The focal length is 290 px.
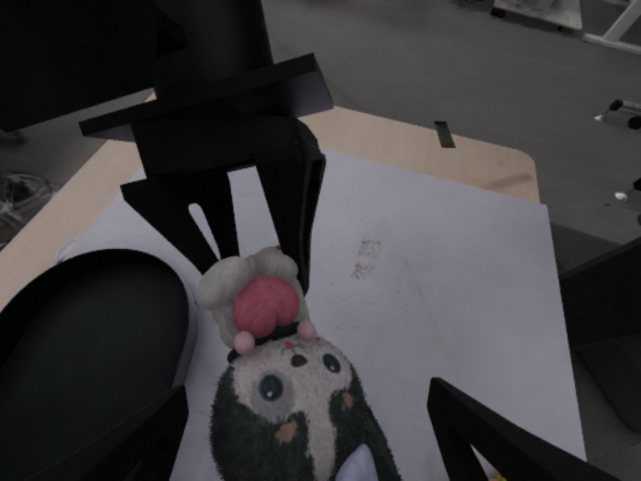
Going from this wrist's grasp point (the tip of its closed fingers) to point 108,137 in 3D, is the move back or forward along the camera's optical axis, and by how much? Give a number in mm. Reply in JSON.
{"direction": "forward", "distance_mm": 22}

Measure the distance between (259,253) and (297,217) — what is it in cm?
3.1

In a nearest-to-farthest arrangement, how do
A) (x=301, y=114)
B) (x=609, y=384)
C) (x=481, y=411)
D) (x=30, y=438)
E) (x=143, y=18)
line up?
(x=143, y=18)
(x=481, y=411)
(x=301, y=114)
(x=30, y=438)
(x=609, y=384)

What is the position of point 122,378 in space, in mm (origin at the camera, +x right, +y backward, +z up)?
(-167, -231, -114)

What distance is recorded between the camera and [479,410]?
80mm

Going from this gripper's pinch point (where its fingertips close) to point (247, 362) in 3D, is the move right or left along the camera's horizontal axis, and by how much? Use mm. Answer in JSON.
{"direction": "left", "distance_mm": 25}

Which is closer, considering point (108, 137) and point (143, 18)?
point (143, 18)

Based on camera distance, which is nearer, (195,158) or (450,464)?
(450,464)

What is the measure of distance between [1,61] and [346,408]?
133 millimetres

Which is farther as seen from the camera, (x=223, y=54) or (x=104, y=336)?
(x=104, y=336)

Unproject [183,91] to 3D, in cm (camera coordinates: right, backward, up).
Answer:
(-5.3, -10.7, 5.7)

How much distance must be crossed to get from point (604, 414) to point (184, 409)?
85.8 centimetres

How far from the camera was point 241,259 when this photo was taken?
0.125m

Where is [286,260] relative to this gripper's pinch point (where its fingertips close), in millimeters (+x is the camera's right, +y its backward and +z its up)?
(-11, -28, 47)

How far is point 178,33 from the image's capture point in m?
0.090

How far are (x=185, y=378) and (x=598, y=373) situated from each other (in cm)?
81.7

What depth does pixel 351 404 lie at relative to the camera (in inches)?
4.48

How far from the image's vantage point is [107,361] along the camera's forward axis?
23.6 cm

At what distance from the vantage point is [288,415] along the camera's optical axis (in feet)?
0.327

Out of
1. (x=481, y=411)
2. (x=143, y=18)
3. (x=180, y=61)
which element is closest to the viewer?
(x=143, y=18)

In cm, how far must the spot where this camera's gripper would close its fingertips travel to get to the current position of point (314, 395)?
0.3

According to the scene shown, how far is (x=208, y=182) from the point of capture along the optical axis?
0.154 m

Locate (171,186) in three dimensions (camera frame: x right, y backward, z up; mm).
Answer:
(-66, -123, 24)

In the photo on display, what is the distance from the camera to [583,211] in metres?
0.711

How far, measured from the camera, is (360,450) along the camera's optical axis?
4.25 inches

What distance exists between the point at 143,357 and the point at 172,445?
18.7cm

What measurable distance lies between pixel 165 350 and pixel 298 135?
0.232 metres
